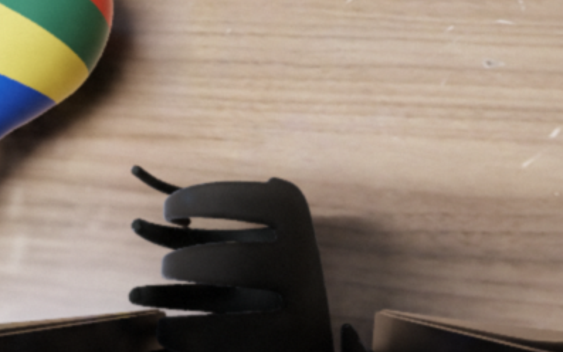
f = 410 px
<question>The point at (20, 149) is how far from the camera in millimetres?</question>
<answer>152 mm.</answer>
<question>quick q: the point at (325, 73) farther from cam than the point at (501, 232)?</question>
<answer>Yes.</answer>
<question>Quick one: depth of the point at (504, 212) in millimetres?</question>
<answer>140 mm.</answer>
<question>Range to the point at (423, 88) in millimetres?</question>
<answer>157 mm.</answer>
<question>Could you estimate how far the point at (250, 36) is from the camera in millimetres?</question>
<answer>167 mm.</answer>
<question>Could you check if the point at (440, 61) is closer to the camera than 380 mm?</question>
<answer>Yes.</answer>
